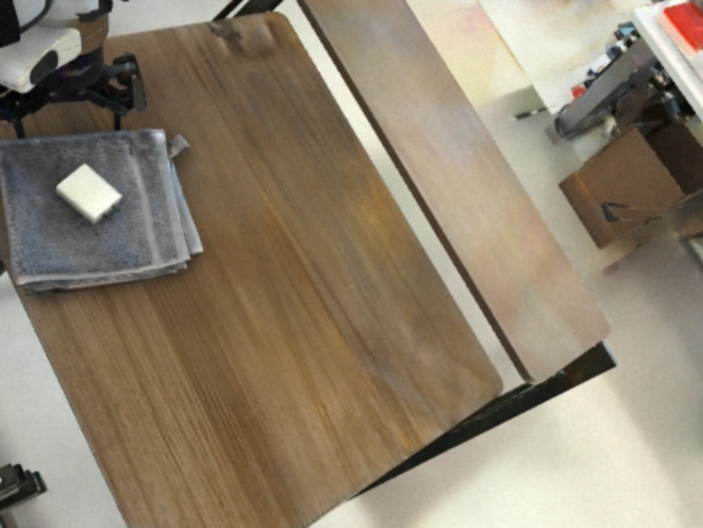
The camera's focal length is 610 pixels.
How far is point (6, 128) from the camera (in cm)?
66.8
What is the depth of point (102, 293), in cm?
64.3
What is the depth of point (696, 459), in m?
1.796
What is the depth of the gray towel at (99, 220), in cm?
68.1
